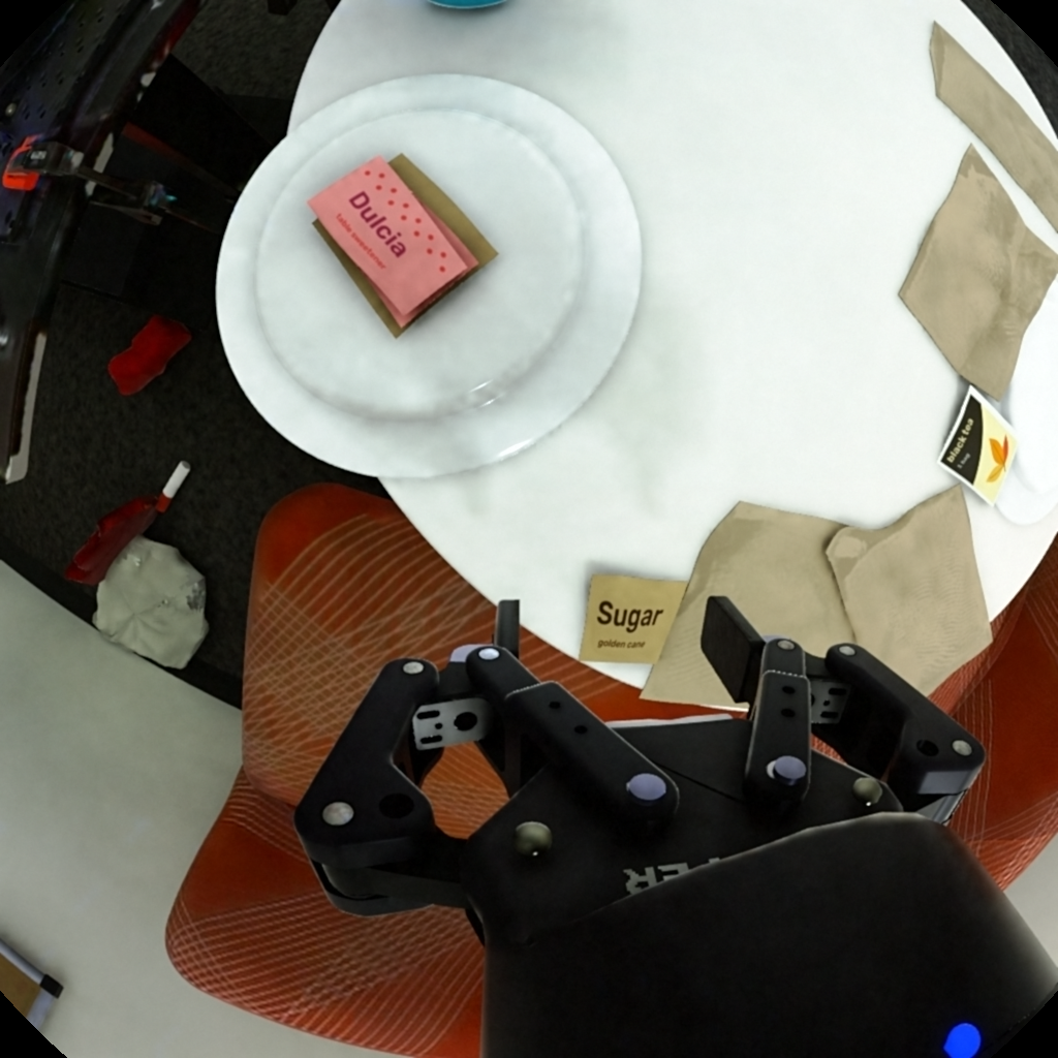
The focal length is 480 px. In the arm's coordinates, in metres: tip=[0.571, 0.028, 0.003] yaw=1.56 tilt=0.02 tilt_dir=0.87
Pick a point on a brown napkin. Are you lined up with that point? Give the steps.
Brown napkin: pixel (928, 558)
Where the gripper would land: (593, 568)
Error right in the picture ≈ 0.204 m
Error up in the picture ≈ 0.004 m
Picture right, in the arm's axes = (cos(yaw), sin(yaw)) = (cos(1.56), sin(1.56)) = (0.011, 1.000)
Picture up, in the arm's axes = (-sin(yaw), cos(yaw)) = (-1.000, 0.011)
Move = error right × picture right + error up × picture up = 0.204 × (0.011, 1.000) + 0.004 × (-1.000, 0.011) = (-0.002, 0.204) m
New position = tip + move = (0.571, 0.028) + (-0.002, 0.204) = (0.569, 0.232) m
Length of the move = √((-0.002)² + 0.204²) = 0.204 m
Lined up (within 0.02 m)? 0.204 ≥ 0.02, so no
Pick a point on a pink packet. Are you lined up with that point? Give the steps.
Pink packet: pixel (408, 245)
Where the gripper would land: (593, 568)
Error right in the picture ≈ -0.073 m
Error up in the picture ≈ 0.130 m
Picture right, in the arm's axes = (cos(yaw), sin(yaw)) = (cos(1.56), sin(1.56)) = (0.011, 1.000)
Picture up, in the arm's axes = (-sin(yaw), cos(yaw)) = (-1.000, 0.011)
Move = error right × picture right + error up × picture up = -0.073 × (0.011, 1.000) + 0.130 × (-1.000, 0.011) = (-0.131, -0.072) m
New position = tip + move = (0.571, 0.028) + (-0.131, -0.072) = (0.440, -0.044) m
Length of the move = √((-0.131)² + (-0.072)²) = 0.149 m
Lined up (within 0.02 m)? 0.149 ≥ 0.02, so no
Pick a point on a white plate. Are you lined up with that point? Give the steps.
White plate: pixel (272, 314)
Where the gripper would land: (593, 568)
Error right in the picture ≈ -0.135 m
Error up in the picture ≈ 0.113 m
Picture right, in the arm's axes = (cos(yaw), sin(yaw)) = (cos(1.56), sin(1.56)) = (0.011, 1.000)
Picture up, in the arm's axes = (-sin(yaw), cos(yaw)) = (-1.000, 0.011)
Move = error right × picture right + error up × picture up = -0.135 × (0.011, 1.000) + 0.113 × (-1.000, 0.011) = (-0.114, -0.134) m
New position = tip + move = (0.571, 0.028) + (-0.114, -0.134) = (0.457, -0.106) m
Length of the move = √((-0.114)² + (-0.134)²) = 0.176 m
Lined up (within 0.02 m)? 0.176 ≥ 0.02, so no
